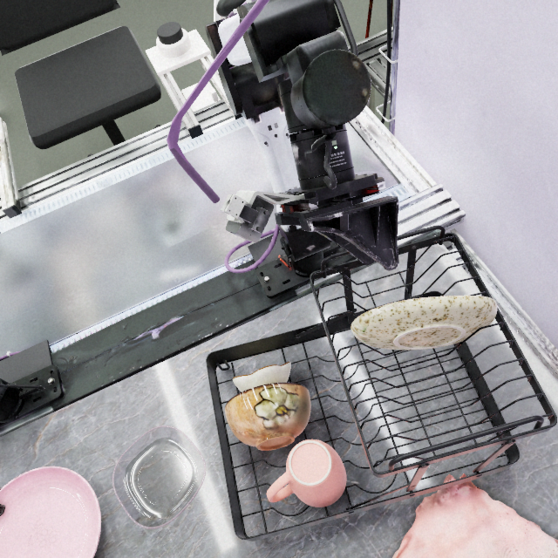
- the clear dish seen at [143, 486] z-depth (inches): 31.4
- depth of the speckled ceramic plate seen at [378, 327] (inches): 22.3
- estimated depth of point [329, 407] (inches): 32.3
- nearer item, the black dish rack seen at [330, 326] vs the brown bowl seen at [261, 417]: brown bowl
